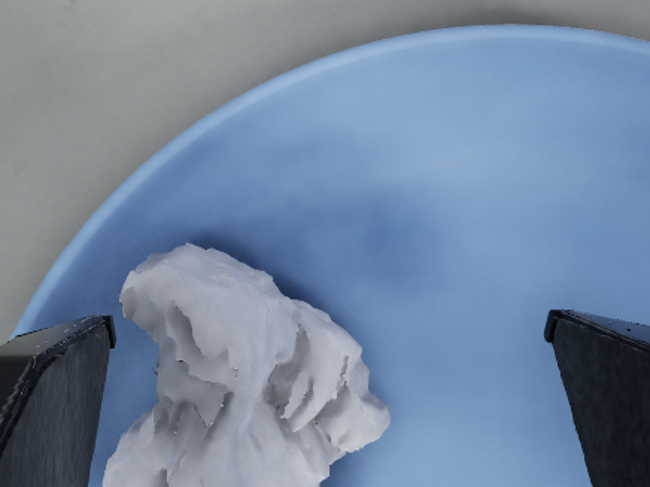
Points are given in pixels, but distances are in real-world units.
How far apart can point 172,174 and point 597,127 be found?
0.08 metres

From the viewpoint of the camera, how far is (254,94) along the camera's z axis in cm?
11.9

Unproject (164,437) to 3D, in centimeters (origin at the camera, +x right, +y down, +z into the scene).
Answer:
(-2.7, 3.3, 10.9)

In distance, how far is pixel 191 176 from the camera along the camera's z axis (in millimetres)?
125

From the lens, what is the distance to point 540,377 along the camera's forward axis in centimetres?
14.1

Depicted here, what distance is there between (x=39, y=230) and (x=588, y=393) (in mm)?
114

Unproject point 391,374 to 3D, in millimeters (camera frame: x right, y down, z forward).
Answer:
(14, 28, 140)

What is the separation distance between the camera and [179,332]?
0.11 m

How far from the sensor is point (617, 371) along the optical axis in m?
0.09

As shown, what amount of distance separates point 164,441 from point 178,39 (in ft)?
0.29

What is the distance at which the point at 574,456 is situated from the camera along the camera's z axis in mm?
139

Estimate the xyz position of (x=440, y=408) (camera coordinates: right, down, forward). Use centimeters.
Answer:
(2.4, 3.5, 13.9)

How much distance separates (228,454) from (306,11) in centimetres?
9.9

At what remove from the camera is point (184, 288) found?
0.11 metres

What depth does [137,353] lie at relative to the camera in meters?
0.13

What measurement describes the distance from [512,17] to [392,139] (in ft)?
0.14

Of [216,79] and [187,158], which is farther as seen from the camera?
[216,79]

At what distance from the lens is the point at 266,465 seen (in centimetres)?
11.6

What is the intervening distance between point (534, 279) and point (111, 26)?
108 mm
